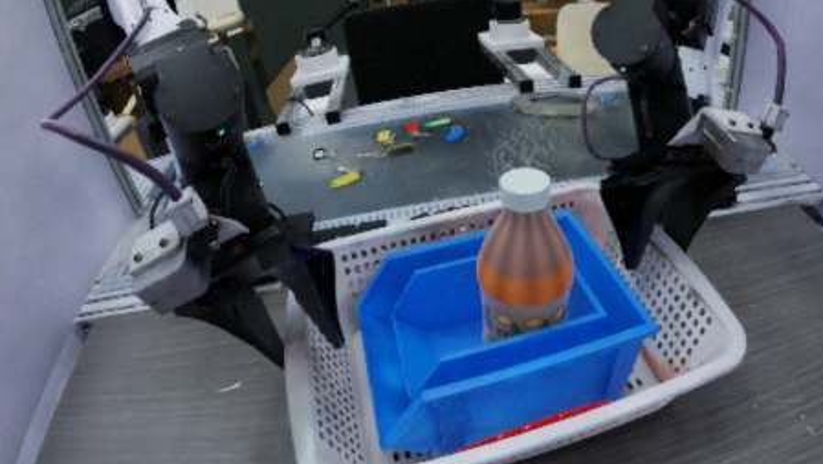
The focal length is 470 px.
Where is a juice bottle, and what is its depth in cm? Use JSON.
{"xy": [514, 259], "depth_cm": 33.6}
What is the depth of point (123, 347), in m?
0.532
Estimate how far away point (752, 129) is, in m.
0.268
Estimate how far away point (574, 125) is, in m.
0.810
